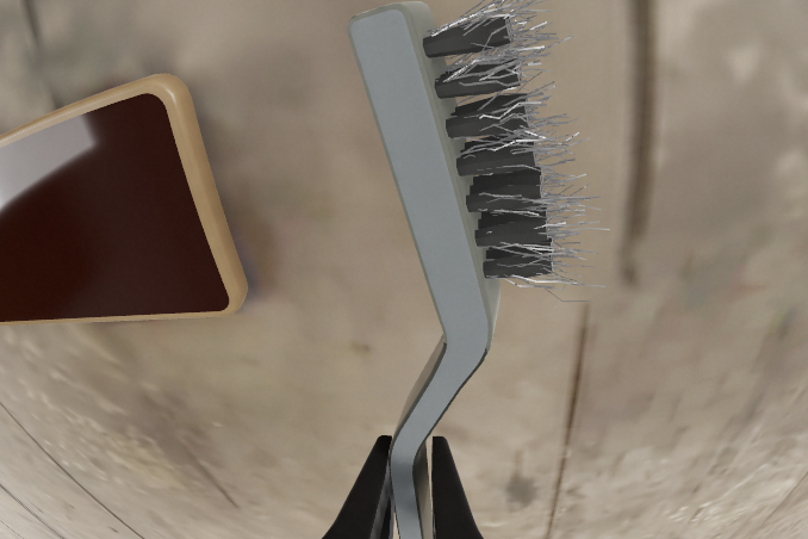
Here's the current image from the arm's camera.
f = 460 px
In this image, how far are the gripper's fingertips from the phone?
Answer:
0.147 m
